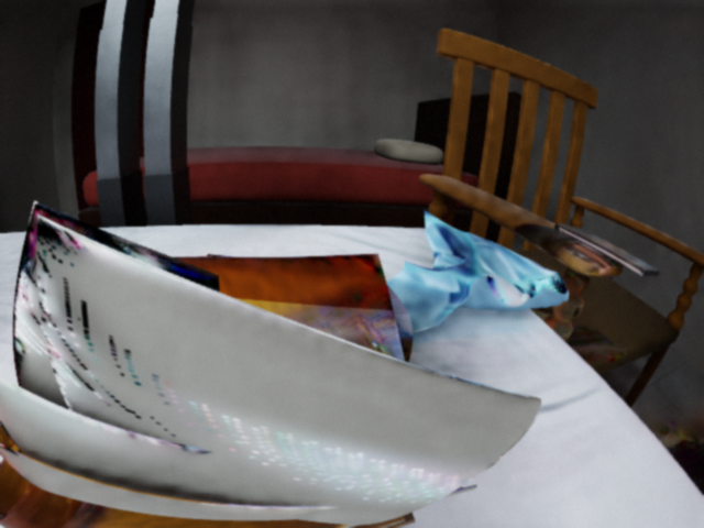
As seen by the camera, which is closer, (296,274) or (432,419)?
(432,419)

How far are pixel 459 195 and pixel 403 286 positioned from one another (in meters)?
0.405

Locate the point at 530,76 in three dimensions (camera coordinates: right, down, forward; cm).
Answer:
(51.0, -53.6, 70.0)

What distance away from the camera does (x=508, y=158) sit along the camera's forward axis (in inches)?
54.35

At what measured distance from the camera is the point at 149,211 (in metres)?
0.420

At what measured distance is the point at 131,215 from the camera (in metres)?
0.437

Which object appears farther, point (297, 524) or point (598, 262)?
point (598, 262)

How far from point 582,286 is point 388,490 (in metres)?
0.419

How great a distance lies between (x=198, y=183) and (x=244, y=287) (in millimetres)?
1308

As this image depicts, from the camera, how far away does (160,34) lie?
0.315m

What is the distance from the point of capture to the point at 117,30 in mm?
292

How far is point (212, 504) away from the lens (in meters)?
0.042

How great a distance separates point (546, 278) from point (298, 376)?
239mm

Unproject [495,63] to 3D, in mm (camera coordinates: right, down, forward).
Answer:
(385, -538, 677)

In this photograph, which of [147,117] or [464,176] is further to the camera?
[464,176]

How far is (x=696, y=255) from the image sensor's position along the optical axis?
1.437 ft

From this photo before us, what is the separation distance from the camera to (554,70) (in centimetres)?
69.8
